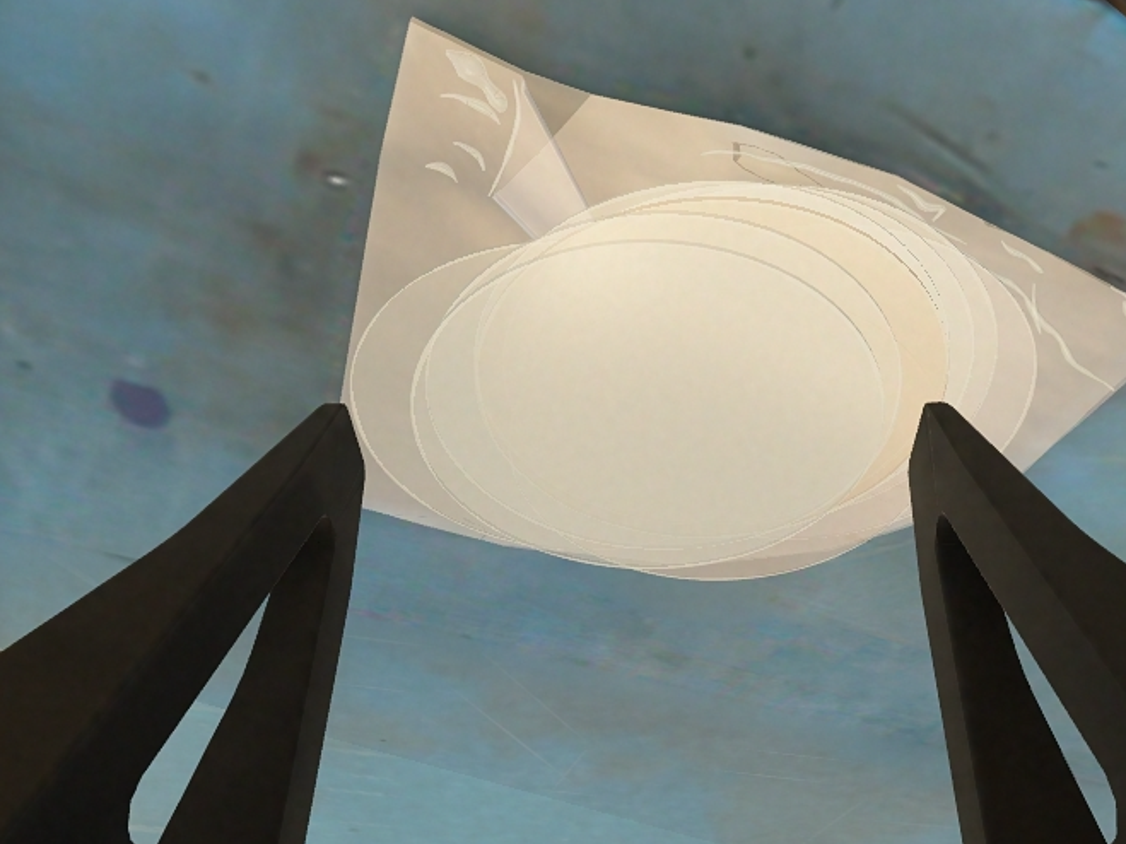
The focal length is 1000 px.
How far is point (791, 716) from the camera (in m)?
0.23
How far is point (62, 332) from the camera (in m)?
0.15
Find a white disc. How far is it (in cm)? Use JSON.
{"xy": [718, 378], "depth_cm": 13.6}
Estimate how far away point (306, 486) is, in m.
0.12
